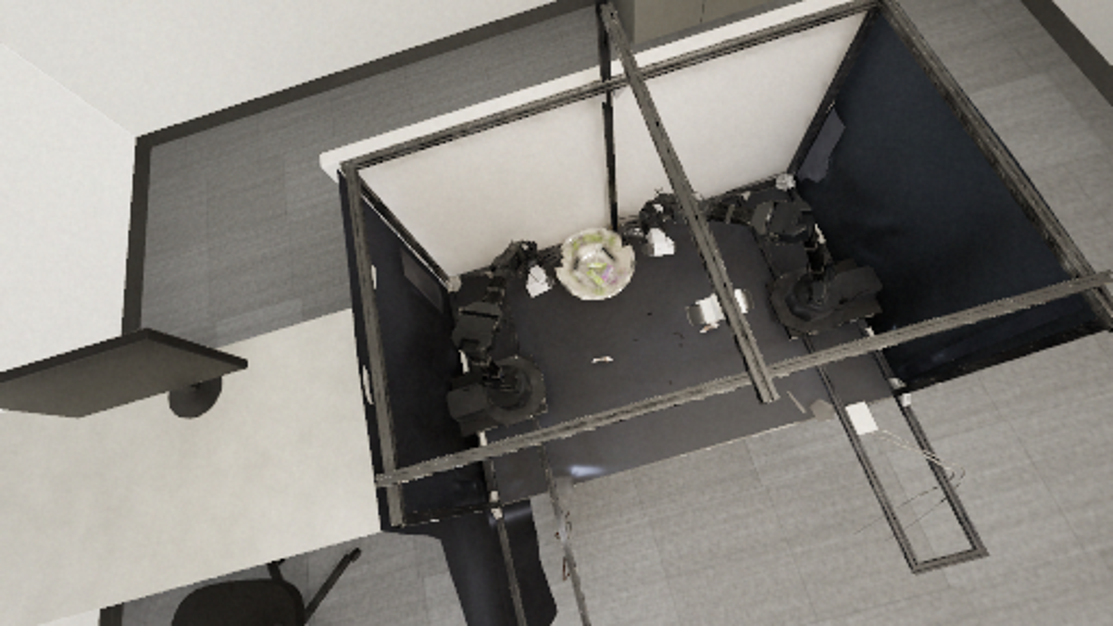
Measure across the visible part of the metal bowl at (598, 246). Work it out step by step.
Actual span ≈ 23.4 cm
Edge pixels: (595, 228), (595, 299)
Span in pixels = 299 - 228 = 71 px
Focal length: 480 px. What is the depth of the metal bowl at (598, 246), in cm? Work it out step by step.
Distance from the camera = focal length · actual span / span in pixels = 480 · 23.4 / 71 = 158.2 cm
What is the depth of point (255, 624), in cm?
165.5
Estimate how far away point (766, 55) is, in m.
1.116
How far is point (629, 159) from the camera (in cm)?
134.7
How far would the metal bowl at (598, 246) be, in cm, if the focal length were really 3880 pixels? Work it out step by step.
Distance from the camera = focal length · actual span / span in pixels = 3880 · 23.4 / 71 = 1278.8 cm
